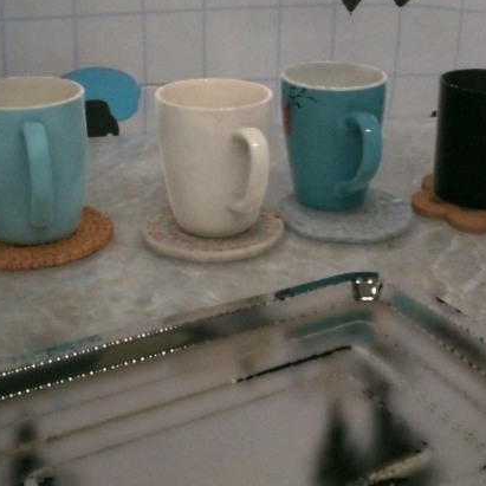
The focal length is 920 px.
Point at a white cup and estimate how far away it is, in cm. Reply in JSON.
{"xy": [199, 155], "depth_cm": 62.4}
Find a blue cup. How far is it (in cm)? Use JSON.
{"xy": [337, 153], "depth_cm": 69.0}
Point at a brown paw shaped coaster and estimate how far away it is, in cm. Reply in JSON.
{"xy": [462, 220], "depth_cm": 71.6}
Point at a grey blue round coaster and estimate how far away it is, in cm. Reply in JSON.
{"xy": [364, 221], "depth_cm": 70.6}
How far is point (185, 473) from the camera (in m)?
0.430
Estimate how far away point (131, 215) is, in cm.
71.7
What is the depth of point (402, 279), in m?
0.605
